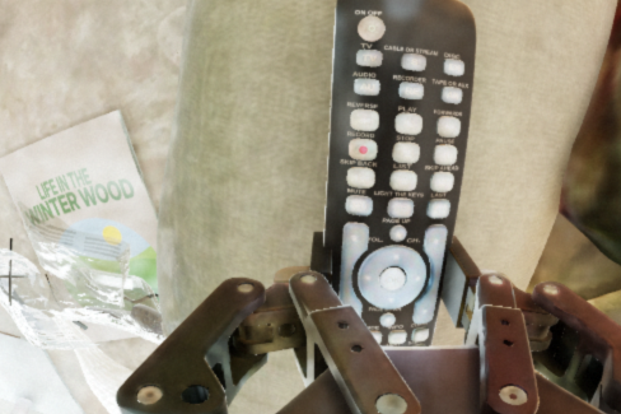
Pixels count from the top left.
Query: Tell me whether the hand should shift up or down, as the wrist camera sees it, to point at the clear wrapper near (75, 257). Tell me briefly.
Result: Shift down, then it points at the clear wrapper.
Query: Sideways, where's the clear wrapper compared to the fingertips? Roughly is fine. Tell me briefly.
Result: From here, 9 in to the left.
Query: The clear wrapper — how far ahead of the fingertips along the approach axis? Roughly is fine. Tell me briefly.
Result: 5 in along the approach axis.
